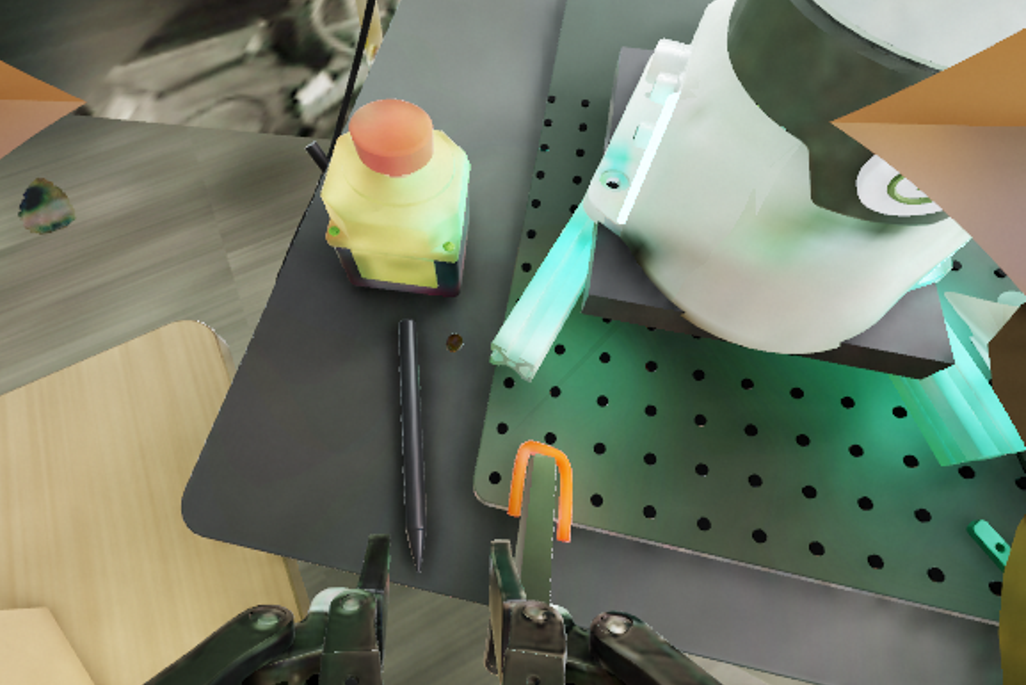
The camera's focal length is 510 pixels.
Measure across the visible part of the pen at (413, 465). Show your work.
Physical span ≈ 13.3 cm
Opposite edges: (408, 318), (417, 572)
Span in the image = sqrt((417 - 408)^2 + (572 - 318)^2) = 254 px
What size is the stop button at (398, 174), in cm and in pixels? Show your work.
Physical span ≈ 11.1 cm
Opposite edges: (385, 287), (408, 101)
Span in the image = sqrt((408 - 385)^2 + (287 - 101)^2) = 187 px
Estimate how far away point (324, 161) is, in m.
0.44
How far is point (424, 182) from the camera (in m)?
0.28
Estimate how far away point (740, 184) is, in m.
0.20
